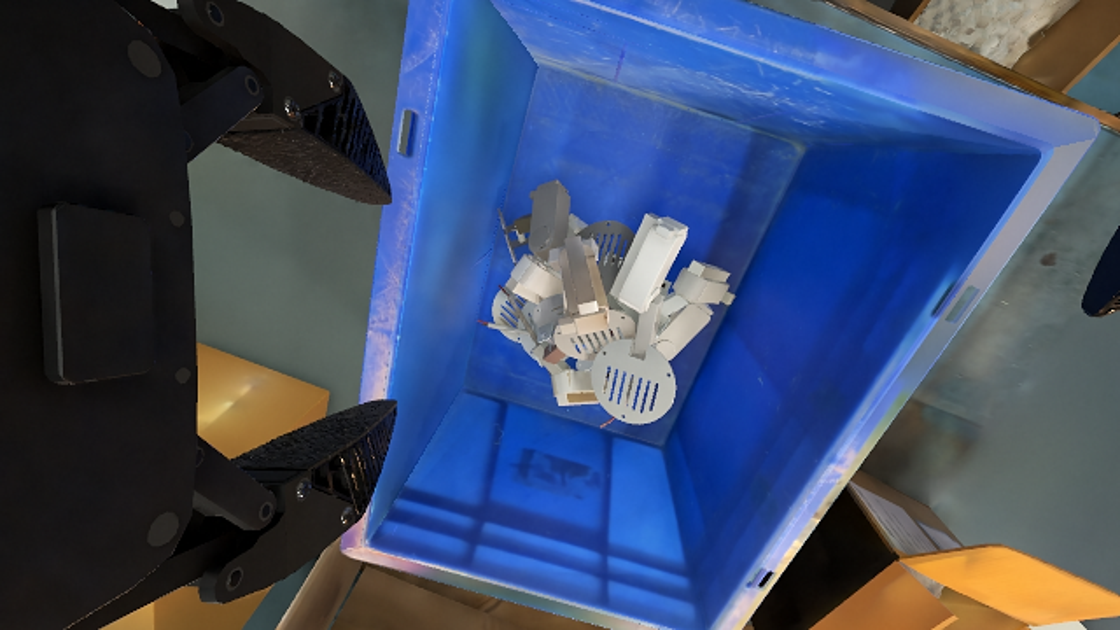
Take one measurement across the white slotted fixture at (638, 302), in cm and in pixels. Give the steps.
True span ≈ 17.8 cm
Edges: (630, 423), (645, 213)
Span in the image = √((645 − 630)² + (423 − 213)²) = 211 px
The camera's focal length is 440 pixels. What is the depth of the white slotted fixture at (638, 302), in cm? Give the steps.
Distance = focal length × true span / span in the image = 440 × 17.8 / 211 = 37.1 cm
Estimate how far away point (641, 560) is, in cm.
38.2
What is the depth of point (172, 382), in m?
0.066
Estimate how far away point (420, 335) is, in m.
0.299
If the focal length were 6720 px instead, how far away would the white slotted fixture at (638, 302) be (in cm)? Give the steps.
Distance = focal length × true span / span in the image = 6720 × 17.8 / 211 = 566.9 cm
